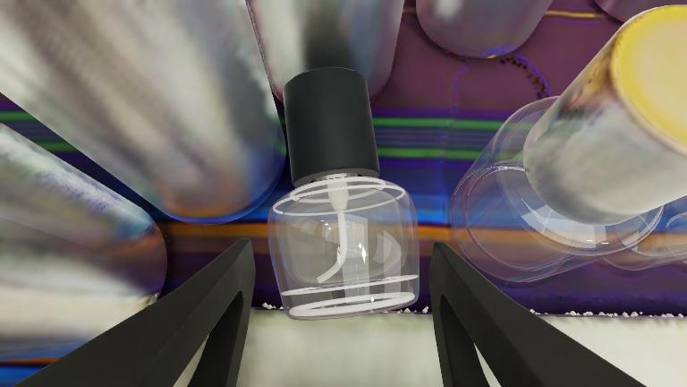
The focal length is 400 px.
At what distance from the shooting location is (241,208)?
0.14m

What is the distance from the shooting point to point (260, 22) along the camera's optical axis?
0.12 meters

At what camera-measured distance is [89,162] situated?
15.3cm

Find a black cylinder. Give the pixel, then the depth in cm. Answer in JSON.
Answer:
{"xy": [326, 136], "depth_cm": 11.3}

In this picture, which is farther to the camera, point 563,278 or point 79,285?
point 563,278

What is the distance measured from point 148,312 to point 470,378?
7.4cm

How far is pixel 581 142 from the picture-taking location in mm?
78

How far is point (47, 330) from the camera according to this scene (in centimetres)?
9.4

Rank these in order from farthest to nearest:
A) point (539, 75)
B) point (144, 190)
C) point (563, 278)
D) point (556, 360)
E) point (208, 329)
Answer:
point (539, 75) > point (563, 278) > point (144, 190) > point (208, 329) > point (556, 360)

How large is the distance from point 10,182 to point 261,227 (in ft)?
0.26

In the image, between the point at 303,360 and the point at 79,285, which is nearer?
the point at 79,285

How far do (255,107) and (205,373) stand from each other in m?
0.07

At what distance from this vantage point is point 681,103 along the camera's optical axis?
0.07m

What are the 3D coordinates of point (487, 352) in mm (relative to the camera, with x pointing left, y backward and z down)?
(-27, -75, 30)

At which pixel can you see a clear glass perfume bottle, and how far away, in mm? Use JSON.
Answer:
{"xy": [368, 264], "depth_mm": 99}

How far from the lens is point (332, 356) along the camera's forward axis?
122 millimetres

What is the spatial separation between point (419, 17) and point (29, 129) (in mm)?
165

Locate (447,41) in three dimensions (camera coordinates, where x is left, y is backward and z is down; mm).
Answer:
(-43, -164, -63)

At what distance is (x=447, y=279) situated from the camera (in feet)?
0.32
